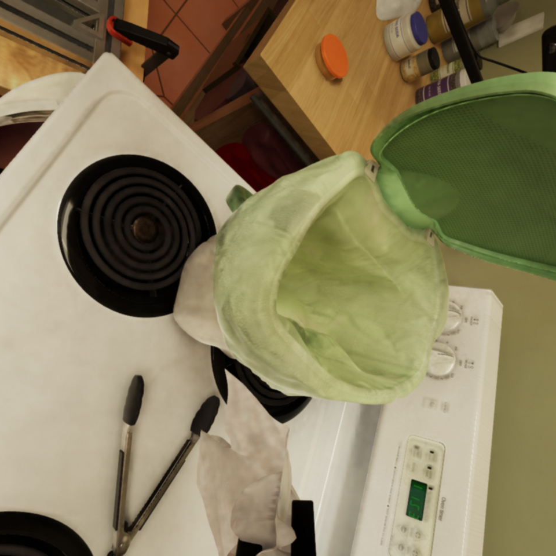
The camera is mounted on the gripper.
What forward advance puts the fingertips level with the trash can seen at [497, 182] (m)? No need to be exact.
Approx. 0.24 meters.
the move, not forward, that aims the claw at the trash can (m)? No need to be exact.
0.19 meters to the right and 0.12 meters up, roughly.
